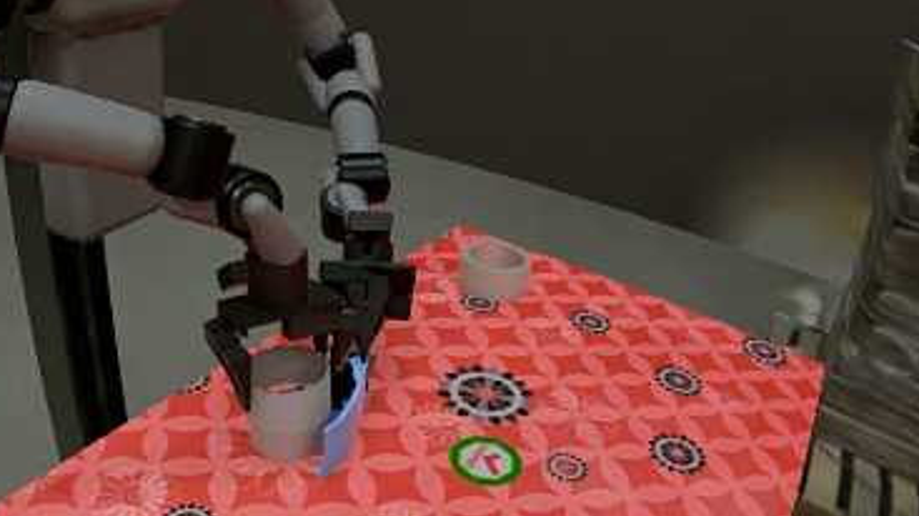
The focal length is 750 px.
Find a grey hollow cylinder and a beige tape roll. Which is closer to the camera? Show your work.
Grey hollow cylinder: pixel (264, 412), depth ≈ 67.7 cm
Beige tape roll: pixel (482, 259), depth ≈ 106.8 cm
Comparison: 67.7 < 106.8
Closer to the camera: grey hollow cylinder
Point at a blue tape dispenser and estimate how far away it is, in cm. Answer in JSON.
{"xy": [336, 424], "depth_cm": 67.7}
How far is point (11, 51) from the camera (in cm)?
86.3
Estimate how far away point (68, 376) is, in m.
1.135
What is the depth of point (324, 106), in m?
1.021
